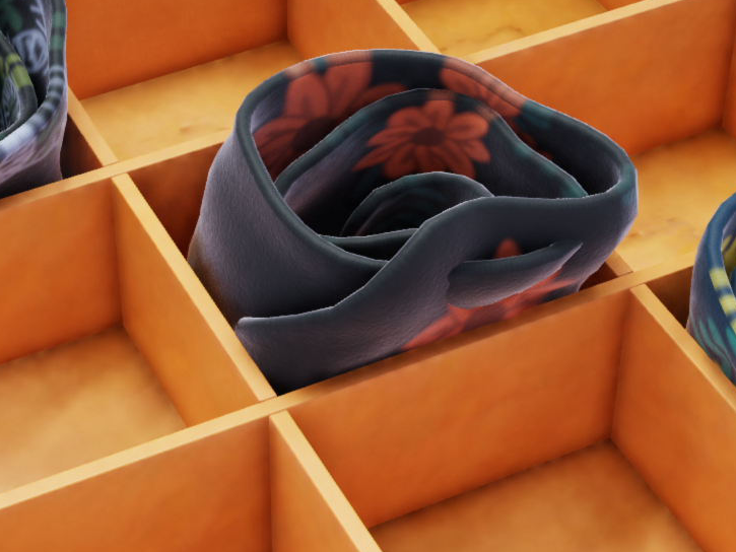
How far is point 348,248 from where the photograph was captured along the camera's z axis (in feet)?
1.52

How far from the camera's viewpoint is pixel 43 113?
48.7 centimetres

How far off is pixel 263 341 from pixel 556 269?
59mm

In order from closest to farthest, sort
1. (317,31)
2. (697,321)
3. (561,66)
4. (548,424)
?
(697,321) < (548,424) < (561,66) < (317,31)

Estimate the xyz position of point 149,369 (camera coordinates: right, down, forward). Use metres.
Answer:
(-0.049, 0.021, 0.521)

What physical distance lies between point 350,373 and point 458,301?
26 mm

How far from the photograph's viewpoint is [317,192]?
20.16 inches

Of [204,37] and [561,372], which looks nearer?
[561,372]

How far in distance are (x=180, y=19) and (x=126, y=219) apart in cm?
10.7

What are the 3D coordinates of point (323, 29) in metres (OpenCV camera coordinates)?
(-0.011, -0.062, 0.588)

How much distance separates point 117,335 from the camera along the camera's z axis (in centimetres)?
52.9

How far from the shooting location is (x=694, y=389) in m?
0.46

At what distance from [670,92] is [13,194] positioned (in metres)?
0.17

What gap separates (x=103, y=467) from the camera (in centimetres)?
43.8

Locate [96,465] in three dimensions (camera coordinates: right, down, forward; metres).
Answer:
(-0.052, 0.036, 0.439)

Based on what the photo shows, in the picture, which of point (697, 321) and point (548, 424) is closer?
point (697, 321)

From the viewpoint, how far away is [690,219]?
0.56 metres

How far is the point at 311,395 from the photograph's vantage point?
45.3 centimetres

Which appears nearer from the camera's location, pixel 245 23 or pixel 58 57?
pixel 58 57

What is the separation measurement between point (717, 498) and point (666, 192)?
11.9cm

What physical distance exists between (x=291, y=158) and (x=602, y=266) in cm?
7.5

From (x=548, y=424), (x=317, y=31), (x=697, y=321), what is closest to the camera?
(x=697, y=321)

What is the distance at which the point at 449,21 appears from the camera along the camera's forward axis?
2.033 ft
